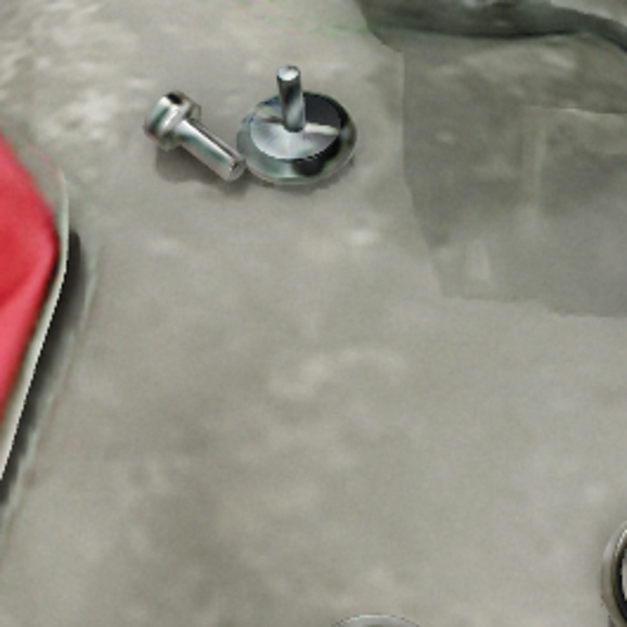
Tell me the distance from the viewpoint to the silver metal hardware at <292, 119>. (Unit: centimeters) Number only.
19.0
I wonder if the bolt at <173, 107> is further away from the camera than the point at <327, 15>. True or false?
False
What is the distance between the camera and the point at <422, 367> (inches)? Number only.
6.7
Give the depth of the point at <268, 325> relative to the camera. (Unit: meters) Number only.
0.177
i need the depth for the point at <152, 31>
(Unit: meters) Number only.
0.229
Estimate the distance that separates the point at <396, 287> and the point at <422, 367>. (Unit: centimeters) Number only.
2.2
